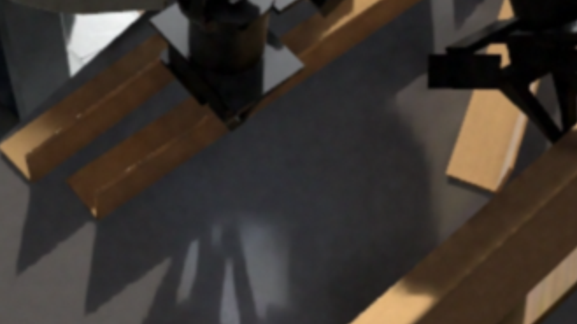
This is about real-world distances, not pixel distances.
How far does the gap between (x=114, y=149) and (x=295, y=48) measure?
189mm

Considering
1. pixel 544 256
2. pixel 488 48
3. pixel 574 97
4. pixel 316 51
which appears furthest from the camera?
pixel 488 48

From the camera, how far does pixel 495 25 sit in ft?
2.357

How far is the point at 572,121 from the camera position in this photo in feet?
2.589

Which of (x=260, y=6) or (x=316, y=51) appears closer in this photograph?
(x=260, y=6)

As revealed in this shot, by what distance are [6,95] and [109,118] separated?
1046 millimetres

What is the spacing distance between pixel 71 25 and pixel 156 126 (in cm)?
116.9

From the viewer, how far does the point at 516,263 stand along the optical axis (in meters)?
0.708

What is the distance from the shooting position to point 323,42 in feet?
3.078

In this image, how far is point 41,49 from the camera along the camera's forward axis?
1817mm

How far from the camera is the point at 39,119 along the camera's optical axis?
92.3 cm

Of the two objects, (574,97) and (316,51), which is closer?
(574,97)

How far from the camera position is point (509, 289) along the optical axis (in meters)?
0.706

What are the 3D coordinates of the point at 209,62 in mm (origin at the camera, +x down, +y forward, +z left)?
(-72, 793, 57)

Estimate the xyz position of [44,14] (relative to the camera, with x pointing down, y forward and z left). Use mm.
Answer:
(-235, 1755, 389)

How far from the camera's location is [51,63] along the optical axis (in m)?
1.874

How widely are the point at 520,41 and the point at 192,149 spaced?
29.8cm

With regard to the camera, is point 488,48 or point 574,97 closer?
point 574,97

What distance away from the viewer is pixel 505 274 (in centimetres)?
70.4

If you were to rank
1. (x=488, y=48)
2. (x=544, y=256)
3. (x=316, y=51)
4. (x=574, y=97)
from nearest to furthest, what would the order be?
(x=544, y=256)
(x=574, y=97)
(x=316, y=51)
(x=488, y=48)

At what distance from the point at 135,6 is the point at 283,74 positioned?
0.134m

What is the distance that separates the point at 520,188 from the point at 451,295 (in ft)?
0.348

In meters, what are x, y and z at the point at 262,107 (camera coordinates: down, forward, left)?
(-0.047, 0.948, 0.023)
